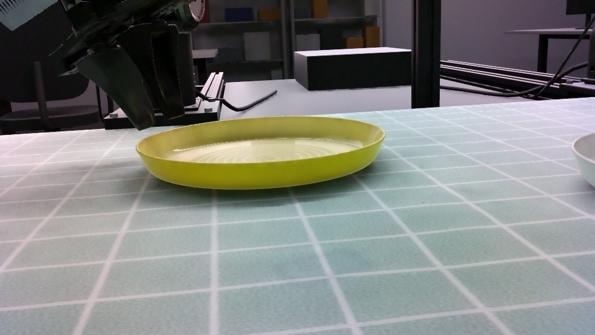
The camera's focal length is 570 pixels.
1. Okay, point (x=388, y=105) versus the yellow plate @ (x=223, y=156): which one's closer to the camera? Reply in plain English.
The yellow plate @ (x=223, y=156) is nearer.
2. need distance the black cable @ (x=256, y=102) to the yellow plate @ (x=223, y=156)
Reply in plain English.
About 52.9 cm.
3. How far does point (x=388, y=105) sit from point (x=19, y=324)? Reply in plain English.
I'd say 74.6 cm.
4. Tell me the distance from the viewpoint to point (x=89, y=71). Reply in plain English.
It's 45.0 cm away.
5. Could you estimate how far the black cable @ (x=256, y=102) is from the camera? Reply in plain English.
I'd estimate 96.5 cm.
